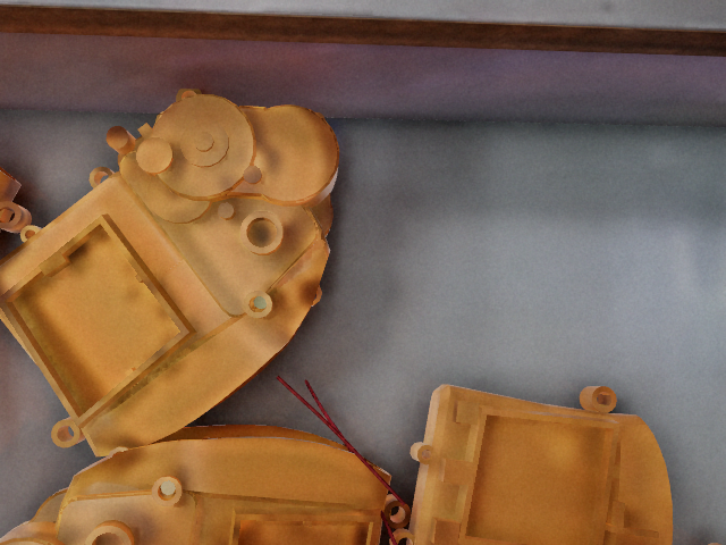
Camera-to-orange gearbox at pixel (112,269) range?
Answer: ~188 millimeters.
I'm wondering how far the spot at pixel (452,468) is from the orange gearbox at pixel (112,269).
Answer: ~106 millimeters.
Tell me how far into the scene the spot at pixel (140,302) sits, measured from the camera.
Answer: ~188 millimeters.
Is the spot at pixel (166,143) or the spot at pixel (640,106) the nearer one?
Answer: The spot at pixel (166,143).
